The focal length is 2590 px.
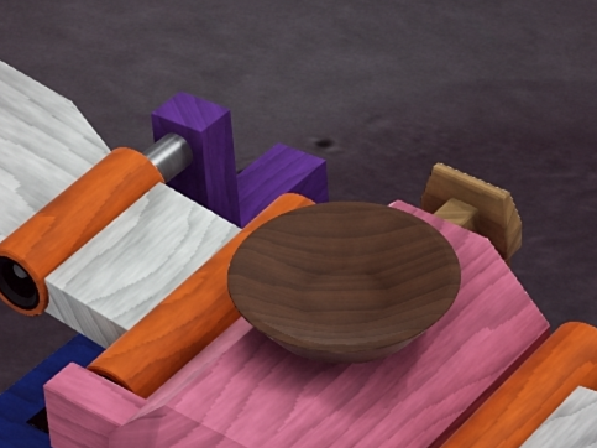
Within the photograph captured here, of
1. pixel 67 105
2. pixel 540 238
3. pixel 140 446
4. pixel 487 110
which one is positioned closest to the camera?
pixel 140 446

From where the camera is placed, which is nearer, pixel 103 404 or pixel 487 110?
pixel 103 404

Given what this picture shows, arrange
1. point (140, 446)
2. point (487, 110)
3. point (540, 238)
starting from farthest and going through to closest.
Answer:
point (487, 110)
point (540, 238)
point (140, 446)

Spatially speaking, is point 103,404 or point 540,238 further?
point 540,238

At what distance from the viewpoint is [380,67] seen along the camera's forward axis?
0.781m

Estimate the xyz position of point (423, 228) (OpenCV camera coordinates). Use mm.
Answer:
(20, 1, 425)

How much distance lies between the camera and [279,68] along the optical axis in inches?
30.74

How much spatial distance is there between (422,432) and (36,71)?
389 millimetres

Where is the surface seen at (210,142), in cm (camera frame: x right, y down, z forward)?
(-1.6, -1.5, 47.2)

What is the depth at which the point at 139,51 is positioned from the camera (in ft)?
2.590

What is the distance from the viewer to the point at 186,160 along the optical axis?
18.57 inches

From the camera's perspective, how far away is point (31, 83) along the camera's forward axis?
47.8 centimetres

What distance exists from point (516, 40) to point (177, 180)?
0.328 meters

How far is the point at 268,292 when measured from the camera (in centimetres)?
41.7

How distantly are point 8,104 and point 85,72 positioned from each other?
30.8 cm

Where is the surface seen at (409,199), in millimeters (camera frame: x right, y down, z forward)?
(31, -7, 727)

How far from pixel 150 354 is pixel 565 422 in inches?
2.74

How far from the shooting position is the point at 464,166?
2.426 ft

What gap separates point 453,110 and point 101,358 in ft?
1.137

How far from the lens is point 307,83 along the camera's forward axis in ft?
2.540

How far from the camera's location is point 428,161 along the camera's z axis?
29.20 inches

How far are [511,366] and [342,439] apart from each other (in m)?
0.038

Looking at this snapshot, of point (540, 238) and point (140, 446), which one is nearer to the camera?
point (140, 446)
